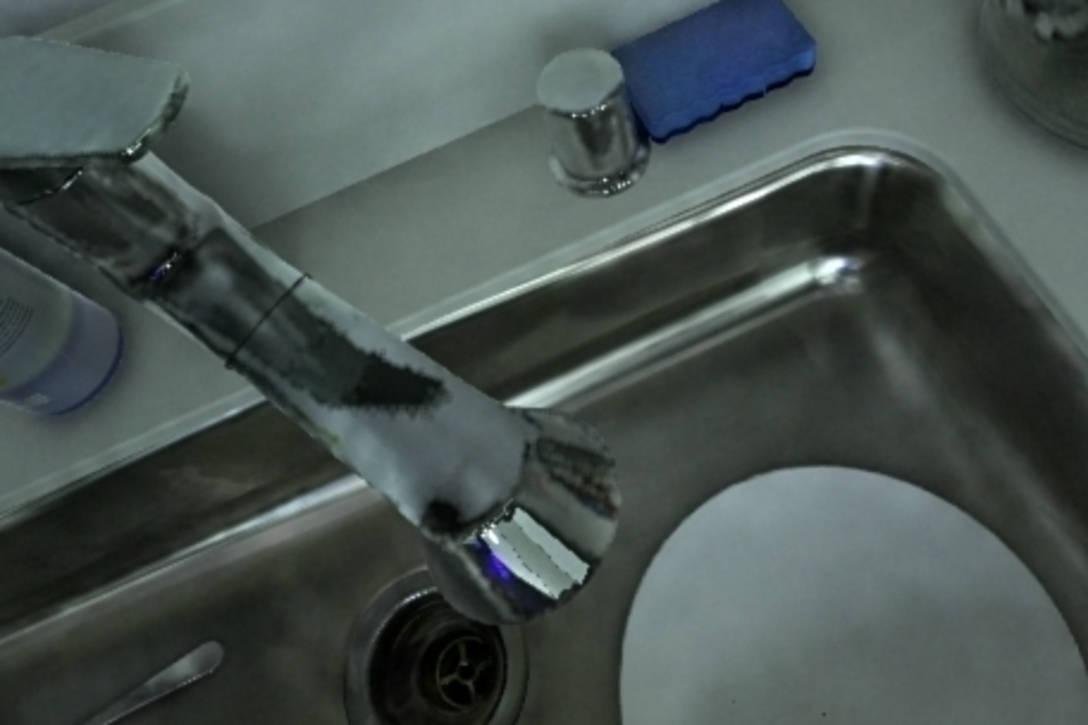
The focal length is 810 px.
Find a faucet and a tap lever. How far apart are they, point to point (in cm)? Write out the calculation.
Faucet: pixel (487, 525), depth ≈ 19.0 cm
Tap lever: pixel (32, 113), depth ≈ 26.4 cm
Difference across the image ≈ 19.2 cm
Depth difference = 26.4 - 19.0 = 7.4 cm
Straight-line distance = sqrt(difference across the image^2 + depth difference^2) = sqrt(19.2^2 + 7.4^2) = 20.6 cm
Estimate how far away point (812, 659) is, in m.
0.441
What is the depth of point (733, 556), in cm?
46.4
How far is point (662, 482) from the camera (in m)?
0.503
